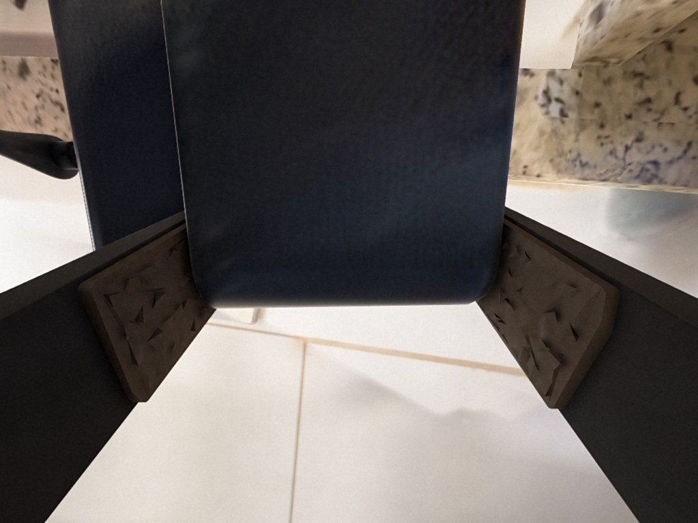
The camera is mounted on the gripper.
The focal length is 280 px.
What's the range from the camera to pixel (271, 301)?

around 67 mm

For this image, is the camera closer to pixel (556, 393) or not, when compared with pixel (129, 139)?

yes

quick q: pixel (495, 272) farther from cam than pixel (141, 208)?

no

Report the depth value at pixel (104, 134).

around 89 mm

Please report the distance between the lens and pixel (219, 297).

around 65 mm

Next, the distance between pixel (556, 393) and pixel (495, 272).

around 26 mm

What distance separates pixel (141, 208) from pixel (129, 139)?

around 22 mm

